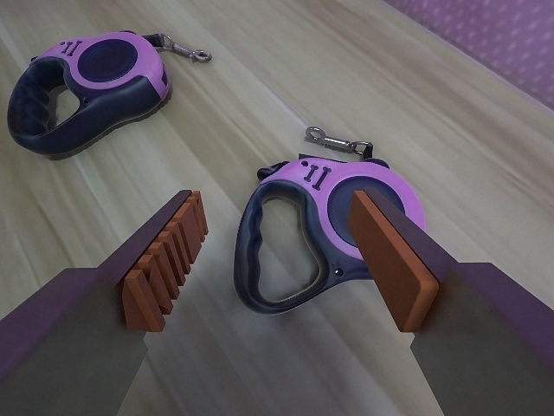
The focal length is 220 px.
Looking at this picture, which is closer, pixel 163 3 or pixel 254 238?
pixel 254 238

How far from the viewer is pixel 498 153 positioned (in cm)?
18.1

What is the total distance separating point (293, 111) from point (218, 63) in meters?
0.094

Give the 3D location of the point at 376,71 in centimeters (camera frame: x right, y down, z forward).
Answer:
(9.7, -13.3, 21.1)

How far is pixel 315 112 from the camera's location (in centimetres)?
19.6

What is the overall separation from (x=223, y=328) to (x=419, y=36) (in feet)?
1.073

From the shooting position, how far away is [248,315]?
0.144 meters

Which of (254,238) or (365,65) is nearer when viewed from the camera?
(254,238)

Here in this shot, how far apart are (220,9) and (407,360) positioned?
36.4cm

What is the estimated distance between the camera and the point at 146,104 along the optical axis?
184 millimetres

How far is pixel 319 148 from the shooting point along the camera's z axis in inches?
7.26

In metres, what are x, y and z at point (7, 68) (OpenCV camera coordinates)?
(-0.270, -0.139, 0.217)

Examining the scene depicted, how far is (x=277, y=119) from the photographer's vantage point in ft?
0.638

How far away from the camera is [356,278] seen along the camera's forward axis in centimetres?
12.8

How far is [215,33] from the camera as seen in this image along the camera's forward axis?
23.0 centimetres

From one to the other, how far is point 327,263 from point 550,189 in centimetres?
19.6

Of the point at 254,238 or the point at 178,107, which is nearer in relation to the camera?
the point at 254,238
